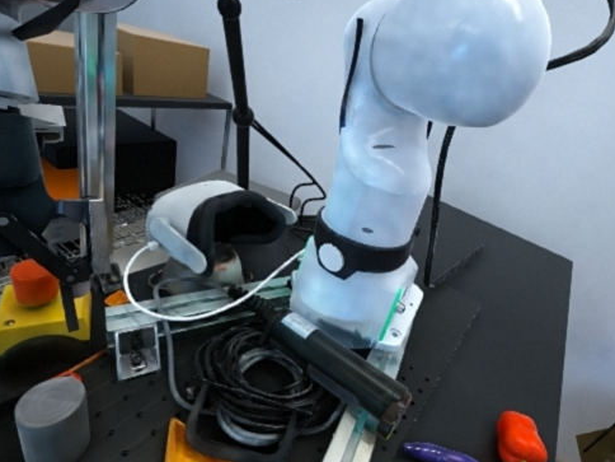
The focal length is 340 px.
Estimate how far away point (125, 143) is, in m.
1.774
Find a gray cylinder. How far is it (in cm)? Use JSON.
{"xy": [64, 402], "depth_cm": 27.4}
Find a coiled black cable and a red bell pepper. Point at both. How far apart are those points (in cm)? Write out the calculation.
Coiled black cable: pixel (224, 373), depth ~ 35.8 cm
Red bell pepper: pixel (521, 453), depth ~ 38.2 cm
Offset in the image plane ~ 33.9 cm
Depth offset = 38.2 - 35.8 = 2.4 cm
Total distance = sqrt(offset in the image plane**2 + depth offset**2) = sqrt(33.9**2 + 2.4**2) = 34.0 cm
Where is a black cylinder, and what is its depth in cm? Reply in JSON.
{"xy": [386, 393], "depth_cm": 33.6}
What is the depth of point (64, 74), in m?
1.111
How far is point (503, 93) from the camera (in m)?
0.241
